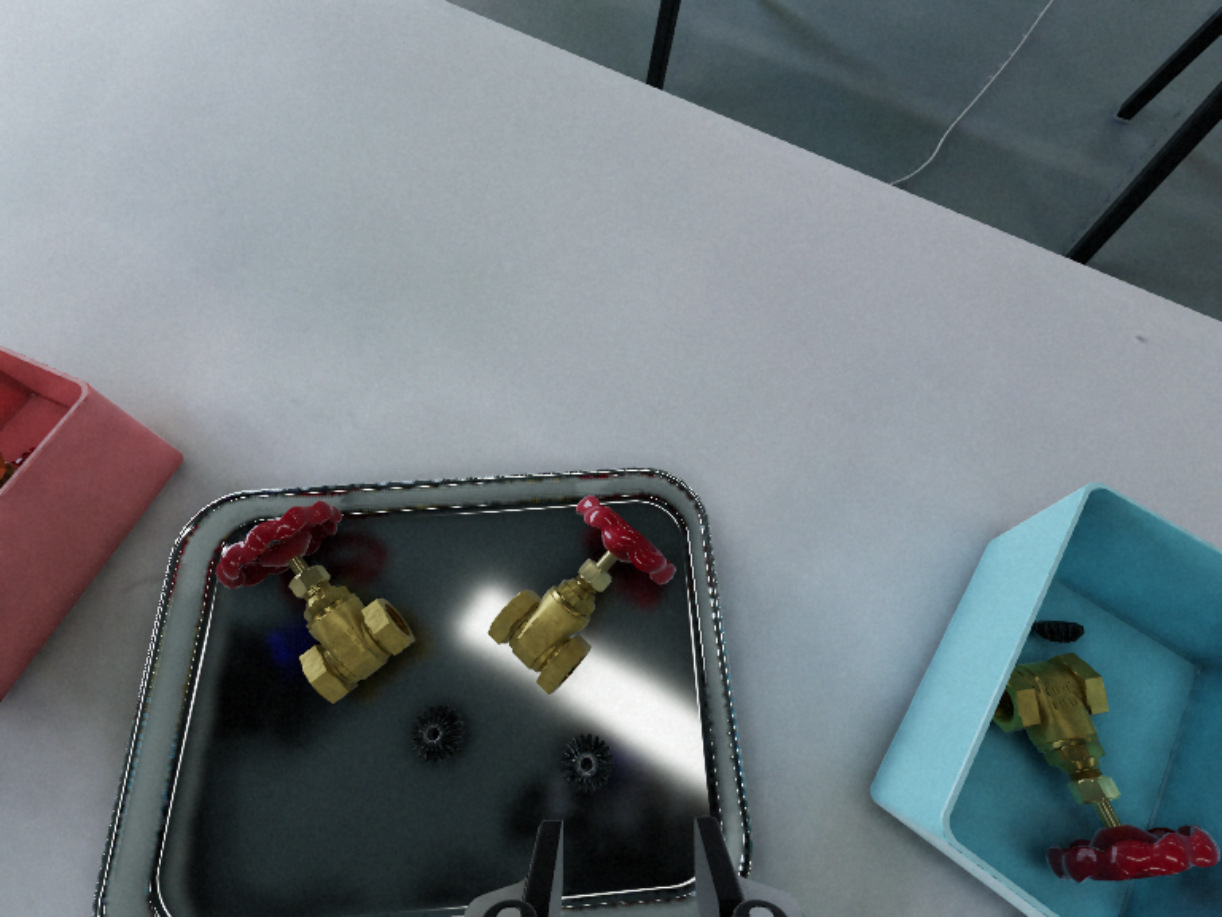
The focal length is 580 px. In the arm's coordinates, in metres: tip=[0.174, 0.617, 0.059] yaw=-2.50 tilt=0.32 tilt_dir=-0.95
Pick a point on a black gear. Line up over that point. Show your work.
Black gear: at (425, 734)
Going straight down, the gripper lands at: (622, 806)
Error right in the picture ≈ -0.078 m
Error up in the picture ≈ 0.026 m
Picture right, in the arm's axes = (cos(yaw), sin(yaw)) = (cos(-2.50), sin(-2.50)) = (-0.801, -0.598)
Picture up, in the arm's axes = (-sin(yaw), cos(yaw)) = (0.598, -0.801)
Move = error right × picture right + error up × picture up = -0.078 × (-0.801, -0.598) + 0.026 × (0.598, -0.801) = (0.078, 0.026) m
Goal = tip + move = (0.174, 0.617) + (0.078, 0.026) = (0.252, 0.643) m
Distance to move = √(0.078² + 0.026²) = 0.082 m
Lined up before the move (within 0.02 m)? 0.082 ≥ 0.02, so no
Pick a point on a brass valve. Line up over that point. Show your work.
Brass valve: at (326, 613)
Going straight down, the gripper lands at: (622, 806)
Error right in the picture ≈ -0.117 m
Error up in the picture ≈ 0.070 m
Picture right, in the arm's axes = (cos(yaw), sin(yaw)) = (cos(-2.50), sin(-2.50)) = (-0.801, -0.598)
Picture up, in the arm's axes = (-sin(yaw), cos(yaw)) = (0.598, -0.801)
Move = error right × picture right + error up × picture up = -0.117 × (-0.801, -0.598) + 0.070 × (0.598, -0.801) = (0.136, 0.014) m
Goal = tip + move = (0.174, 0.617) + (0.136, 0.014) = (0.310, 0.631) m
Distance to move = √(0.136² + 0.014²) = 0.137 m
Lined up before the move (within 0.02 m)? 0.137 ≥ 0.02, so no
